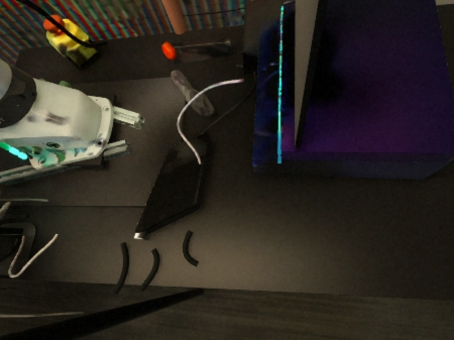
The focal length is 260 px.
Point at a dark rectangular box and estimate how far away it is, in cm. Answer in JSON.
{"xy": [271, 87], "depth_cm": 48.0}
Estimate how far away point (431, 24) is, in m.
0.434
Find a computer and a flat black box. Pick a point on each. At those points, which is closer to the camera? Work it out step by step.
Computer: pixel (337, 104), depth ≈ 41.8 cm
Flat black box: pixel (179, 190), depth ≈ 49.6 cm
Comparison: 41.8 < 49.6
Closer to the camera: computer
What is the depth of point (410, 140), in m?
0.384
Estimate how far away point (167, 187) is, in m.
0.501
